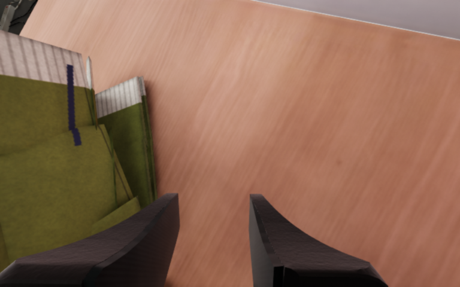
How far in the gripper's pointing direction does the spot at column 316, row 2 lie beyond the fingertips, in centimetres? 12.3 cm
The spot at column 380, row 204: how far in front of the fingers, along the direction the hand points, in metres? 0.038 m
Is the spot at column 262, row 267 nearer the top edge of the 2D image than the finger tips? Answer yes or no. No
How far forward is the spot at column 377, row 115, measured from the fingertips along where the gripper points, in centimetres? 6.7 cm
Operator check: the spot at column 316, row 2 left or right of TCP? Right
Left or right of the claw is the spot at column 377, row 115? Right
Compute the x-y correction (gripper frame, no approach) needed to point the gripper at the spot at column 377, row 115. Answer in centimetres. Right: 12.1 cm, up: 4.0 cm
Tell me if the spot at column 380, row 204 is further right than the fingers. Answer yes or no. Yes
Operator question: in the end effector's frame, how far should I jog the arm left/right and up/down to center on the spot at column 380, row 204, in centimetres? Right: 11.6 cm, down: 2.0 cm
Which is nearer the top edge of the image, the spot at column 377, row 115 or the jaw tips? The spot at column 377, row 115
